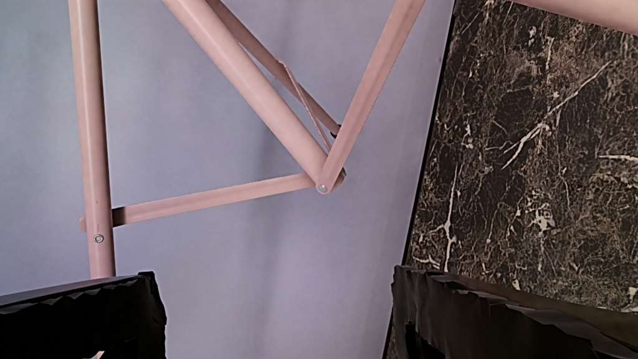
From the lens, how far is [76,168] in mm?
493

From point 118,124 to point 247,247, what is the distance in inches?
10.68

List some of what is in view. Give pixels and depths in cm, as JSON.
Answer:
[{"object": "pink music stand", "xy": [320, 170], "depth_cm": 23.1}]

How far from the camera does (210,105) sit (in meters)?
0.55

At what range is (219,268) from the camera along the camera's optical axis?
0.58 metres

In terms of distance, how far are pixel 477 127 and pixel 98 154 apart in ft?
1.72

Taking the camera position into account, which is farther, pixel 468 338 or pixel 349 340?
pixel 349 340

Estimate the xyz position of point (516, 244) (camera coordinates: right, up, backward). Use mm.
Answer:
(260, -86, -458)

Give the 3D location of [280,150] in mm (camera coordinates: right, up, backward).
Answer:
(-65, 49, -595)

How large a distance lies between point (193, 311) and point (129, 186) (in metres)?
0.23

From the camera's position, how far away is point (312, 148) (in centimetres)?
22.6

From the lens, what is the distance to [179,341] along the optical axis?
22.43 inches

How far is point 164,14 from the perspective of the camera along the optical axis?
0.51m

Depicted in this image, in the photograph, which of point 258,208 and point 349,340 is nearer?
point 258,208

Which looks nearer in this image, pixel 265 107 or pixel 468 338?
pixel 468 338

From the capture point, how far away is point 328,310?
2.172ft

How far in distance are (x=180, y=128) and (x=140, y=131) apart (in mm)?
55

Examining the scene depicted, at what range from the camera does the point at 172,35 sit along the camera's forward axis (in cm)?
51.7
